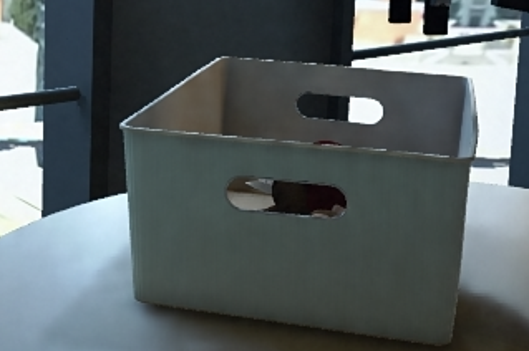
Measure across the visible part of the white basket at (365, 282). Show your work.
Physical span ~ 27.6 cm
Opposite edges: (126, 168), (465, 212)
Span in the image = sqrt((465 - 126)**2 + (212 - 168)**2) = 342 px
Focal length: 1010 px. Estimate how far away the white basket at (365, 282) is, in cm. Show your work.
Distance from the camera = focal length * physical span / span in the image = 1010 * 27.6 / 342 = 81.5 cm
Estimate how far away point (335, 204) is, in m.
1.002
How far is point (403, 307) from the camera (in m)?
0.808
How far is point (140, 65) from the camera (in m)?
2.596
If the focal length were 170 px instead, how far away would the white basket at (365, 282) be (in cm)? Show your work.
Distance from the camera = focal length * physical span / span in the image = 170 * 27.6 / 342 = 13.7 cm
